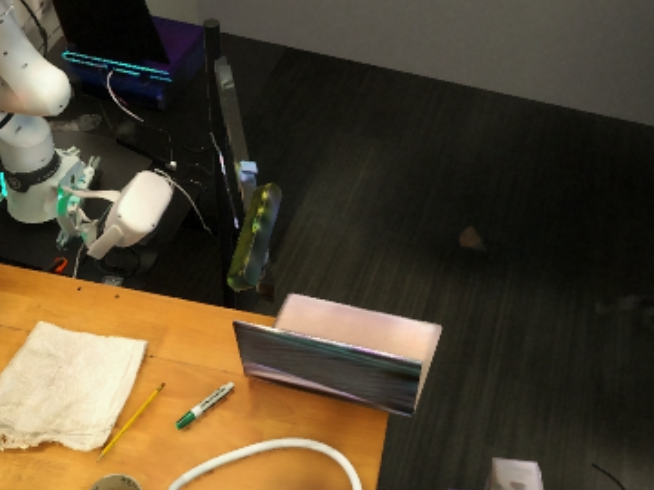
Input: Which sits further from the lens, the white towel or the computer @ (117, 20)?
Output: the computer
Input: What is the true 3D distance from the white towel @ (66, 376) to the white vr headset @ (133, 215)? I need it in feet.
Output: 1.2 feet
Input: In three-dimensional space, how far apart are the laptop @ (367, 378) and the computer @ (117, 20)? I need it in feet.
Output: 4.2 feet
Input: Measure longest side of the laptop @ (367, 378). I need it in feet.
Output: 1.0 feet
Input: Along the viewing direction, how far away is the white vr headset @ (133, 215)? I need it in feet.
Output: 5.3 feet
